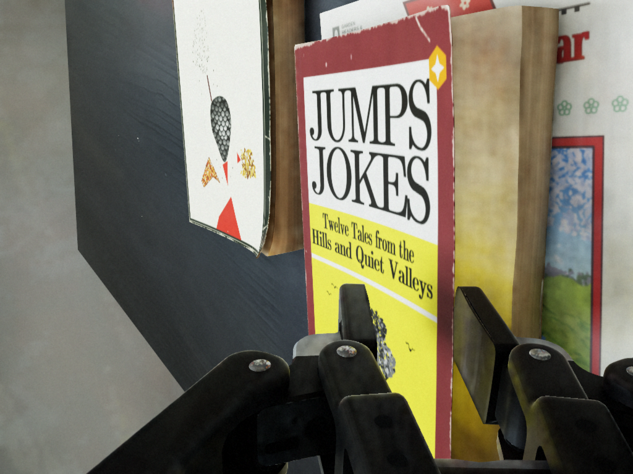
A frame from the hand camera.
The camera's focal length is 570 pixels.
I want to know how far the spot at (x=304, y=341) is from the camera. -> About 13.7 cm.
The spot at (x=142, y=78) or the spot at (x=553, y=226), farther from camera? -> The spot at (x=142, y=78).
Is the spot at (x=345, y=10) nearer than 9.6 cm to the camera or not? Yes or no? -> No.
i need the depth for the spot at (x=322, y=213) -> About 22.9 cm.
